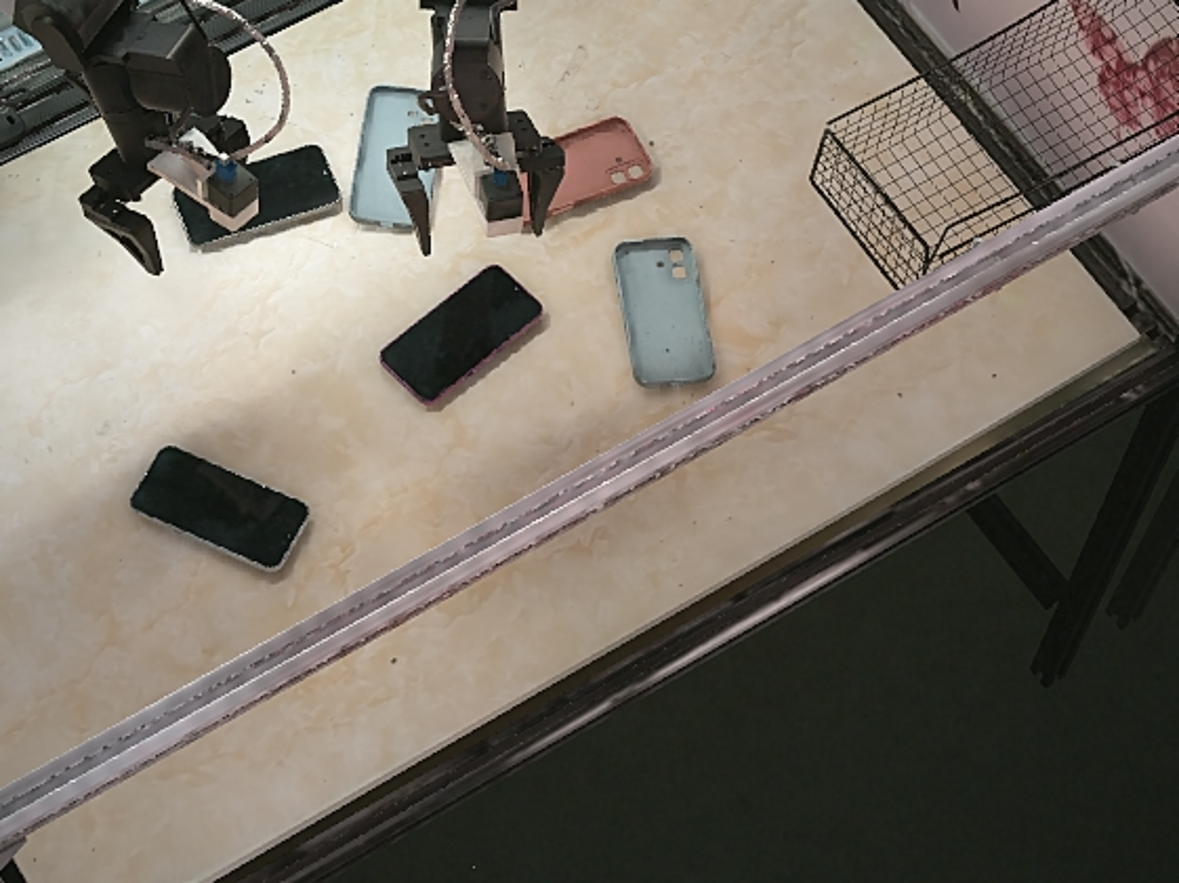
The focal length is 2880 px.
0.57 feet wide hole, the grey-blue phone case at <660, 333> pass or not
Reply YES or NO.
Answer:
YES
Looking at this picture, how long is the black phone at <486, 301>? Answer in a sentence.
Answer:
From one end to the other, the black phone at <486, 301> is roughly 0.5 feet.
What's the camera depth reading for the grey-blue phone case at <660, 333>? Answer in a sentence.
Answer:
Relative to the camera, the grey-blue phone case at <660, 333> sits at a depth of 8.5 feet.
